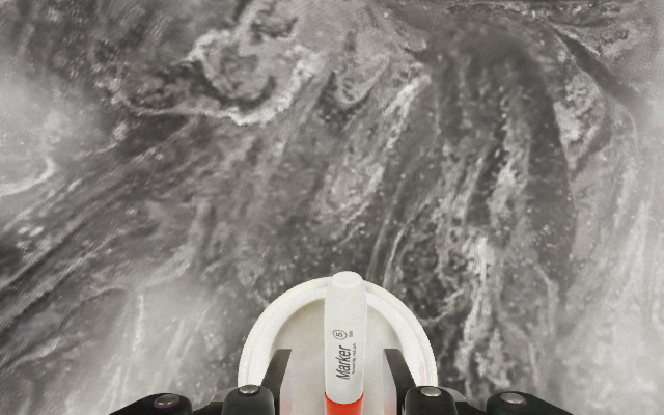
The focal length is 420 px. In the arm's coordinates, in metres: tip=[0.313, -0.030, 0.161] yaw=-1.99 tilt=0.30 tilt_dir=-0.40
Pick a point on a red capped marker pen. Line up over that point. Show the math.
Red capped marker pen: at (337, 324)
Spot straight below the gripper: (336, 367)
Offset right in the picture ≈ 0.001 m
Offset up in the picture ≈ 0.020 m
Picture right, in the arm's axes = (cos(yaw), sin(yaw)) = (cos(-1.99), sin(-1.99)) = (-0.407, -0.913)
Picture up, in the arm's axes = (-sin(yaw), cos(yaw)) = (0.913, -0.407)
Move = offset right × picture right + offset up × picture up = 0.001 × (-0.407, -0.913) + 0.020 × (0.913, -0.407) = (0.018, -0.009) m
New position = tip + move = (0.313, -0.030) + (0.018, -0.009) = (0.331, -0.039) m
Distance to move = √(0.018² + (-0.009)²) = 0.02012 m
Lined up before the move (within 0.02 m)? 0.02012 ≥ 0.02, so no
